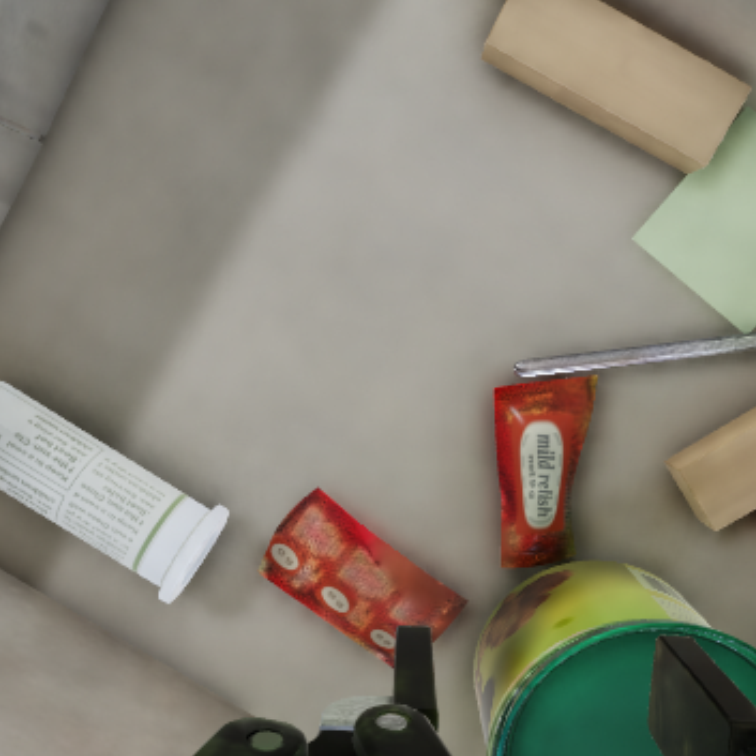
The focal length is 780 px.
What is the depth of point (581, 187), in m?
0.251
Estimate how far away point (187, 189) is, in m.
0.256
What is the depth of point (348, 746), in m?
0.120
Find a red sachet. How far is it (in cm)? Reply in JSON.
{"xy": [551, 440], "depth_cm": 25.7}
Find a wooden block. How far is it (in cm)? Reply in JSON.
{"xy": [688, 123], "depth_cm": 23.1}
